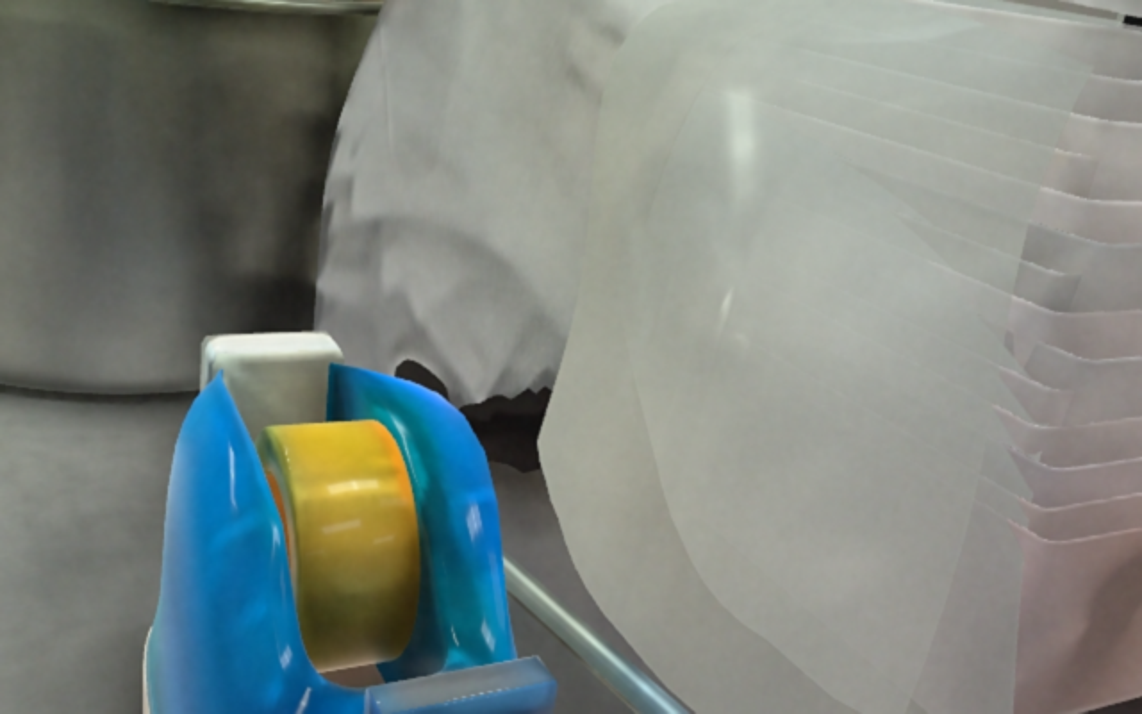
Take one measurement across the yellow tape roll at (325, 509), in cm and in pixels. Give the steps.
Actual size ≈ 3.7 cm
Edges: (322, 423), (380, 661)
Size in the image = √((380 - 322)² + (661 - 423)²) = 245 px
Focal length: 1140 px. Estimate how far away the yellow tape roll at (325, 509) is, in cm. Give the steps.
Distance from the camera = focal length · actual size / size in the image = 1140 · 3.7 / 245 = 17.2 cm
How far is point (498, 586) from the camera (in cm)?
16.2
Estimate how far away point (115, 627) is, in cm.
22.6
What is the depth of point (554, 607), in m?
0.255
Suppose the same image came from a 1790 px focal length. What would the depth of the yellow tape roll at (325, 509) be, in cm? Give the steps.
Distance from the camera = focal length · actual size / size in the image = 1790 · 3.7 / 245 = 27.0 cm
